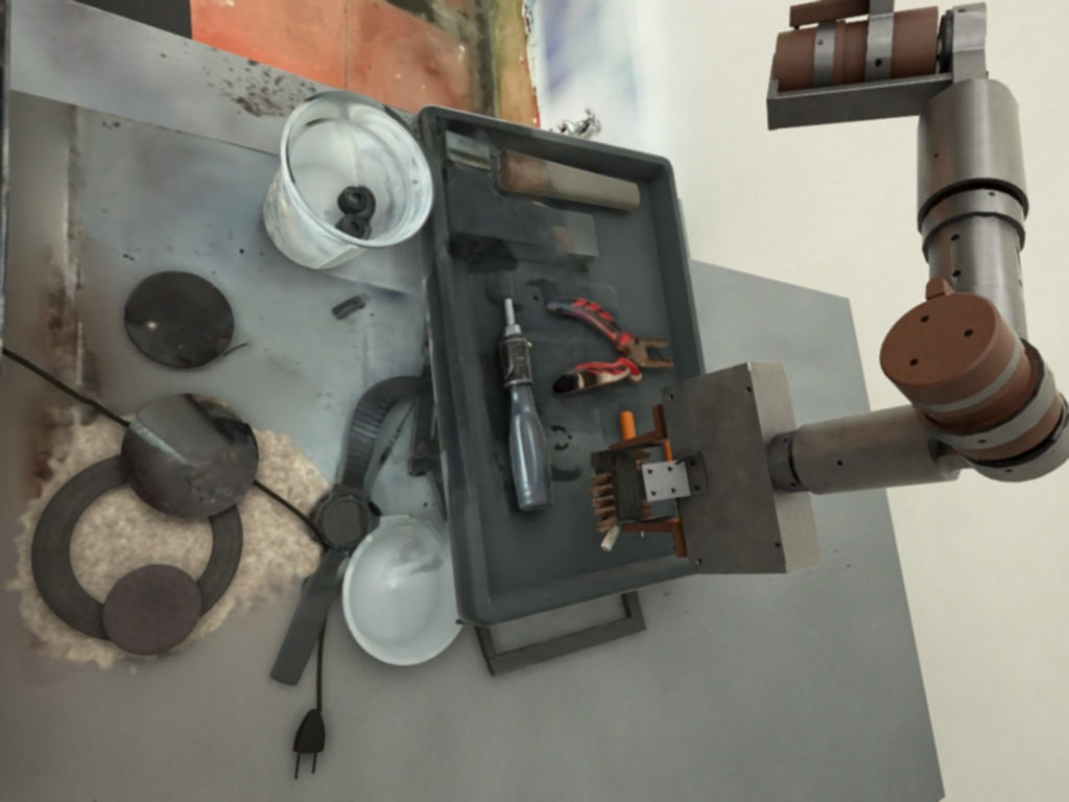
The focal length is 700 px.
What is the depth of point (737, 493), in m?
0.491
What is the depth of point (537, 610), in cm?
55.7
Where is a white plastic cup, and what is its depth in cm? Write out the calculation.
Location: (421, 617)
Opposite edges: (388, 522), (409, 665)
Size in pixels = √((409 - 388)² + (665 - 522)²) = 145 px
True size ≈ 11.0 cm
Distance = focal length · true size / size in pixels = 700 · 11.0 / 145 = 53.1 cm
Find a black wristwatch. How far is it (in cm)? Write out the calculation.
Location: (345, 514)
Opposite edges: (279, 681), (400, 376)
Size in pixels = √((400 - 279)² + (681 - 376)²) = 328 px
True size ≈ 25.3 cm
Distance = focal length · true size / size in pixels = 700 · 25.3 / 328 = 54.0 cm
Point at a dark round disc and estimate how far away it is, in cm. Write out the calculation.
Location: (214, 449)
Opposite edges: (189, 393), (189, 517)
Size in pixels = 517 - 393 = 124 px
True size ≈ 8.9 cm
Distance = focal length · true size / size in pixels = 700 · 8.9 / 124 = 50.2 cm
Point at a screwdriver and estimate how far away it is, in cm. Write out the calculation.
Location: (530, 493)
Opposite edges: (507, 298), (537, 509)
Size in pixels = √((537 - 507)² + (509 - 298)²) = 213 px
True size ≈ 18.5 cm
Distance = focal length · true size / size in pixels = 700 · 18.5 / 213 = 60.8 cm
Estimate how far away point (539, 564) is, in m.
0.601
